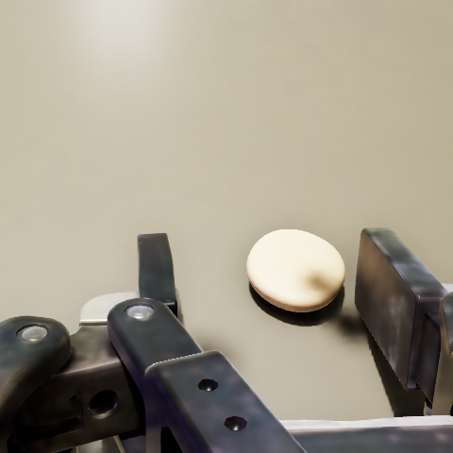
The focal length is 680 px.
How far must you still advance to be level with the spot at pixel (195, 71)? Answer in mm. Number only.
85
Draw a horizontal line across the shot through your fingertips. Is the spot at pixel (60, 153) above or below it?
above
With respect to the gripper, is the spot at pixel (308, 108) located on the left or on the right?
right
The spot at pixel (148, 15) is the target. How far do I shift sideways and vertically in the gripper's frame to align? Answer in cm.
left 2.5, then up 5.1
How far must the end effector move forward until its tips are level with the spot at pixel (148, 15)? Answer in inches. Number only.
4.6
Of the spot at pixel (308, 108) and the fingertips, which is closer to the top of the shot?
the spot at pixel (308, 108)
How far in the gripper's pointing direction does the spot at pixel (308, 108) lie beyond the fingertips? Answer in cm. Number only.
6.5
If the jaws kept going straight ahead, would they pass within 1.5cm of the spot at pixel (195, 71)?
no
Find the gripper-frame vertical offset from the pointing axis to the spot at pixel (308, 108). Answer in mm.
up 26
